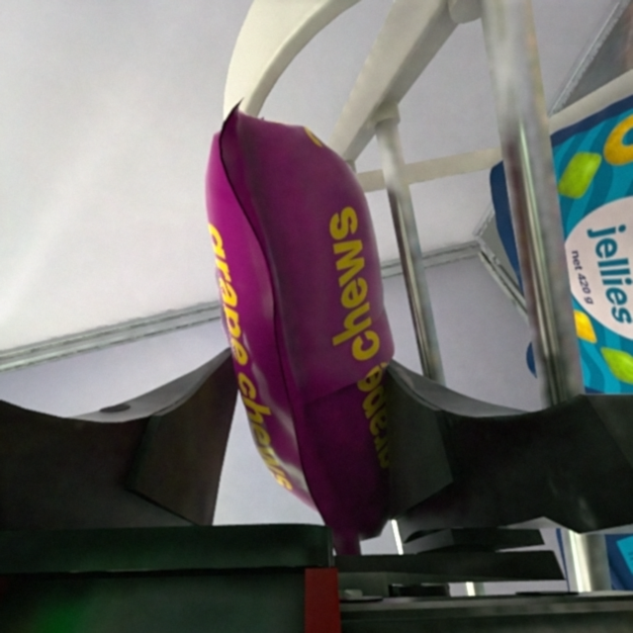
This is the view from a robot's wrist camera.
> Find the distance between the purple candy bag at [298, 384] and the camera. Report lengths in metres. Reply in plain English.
Looks like 0.082 metres.
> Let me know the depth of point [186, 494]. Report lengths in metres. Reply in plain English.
Approximately 0.084 metres.
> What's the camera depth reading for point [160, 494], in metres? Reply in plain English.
Roughly 0.070 metres.
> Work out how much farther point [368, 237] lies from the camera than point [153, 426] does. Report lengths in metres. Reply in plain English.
Depth difference is 0.033 metres.
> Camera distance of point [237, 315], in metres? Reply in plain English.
Around 0.089 metres.
